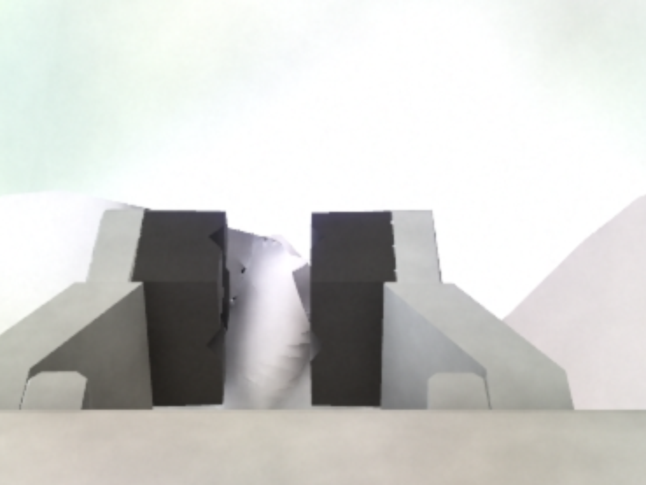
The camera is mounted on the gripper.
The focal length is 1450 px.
> Guess how far pixel [529, 168] is from the lens.
A) 361 mm B) 736 mm
A
> Which has more distance from the camera: pixel [349, 139] or pixel [513, 449]?
A) pixel [513, 449] B) pixel [349, 139]
B
> Pixel [231, 116] vs pixel [491, 398]: how much deeper into the scene is the first?
A) 228 mm B) 133 mm
A
> Check: pixel [347, 154] nearer than 300 mm to camera?
A) Yes B) No
B
> Tell me the distance from the viewpoint to pixel [643, 228].
A) 154 mm B) 66 mm C) 101 mm D) 235 mm
D
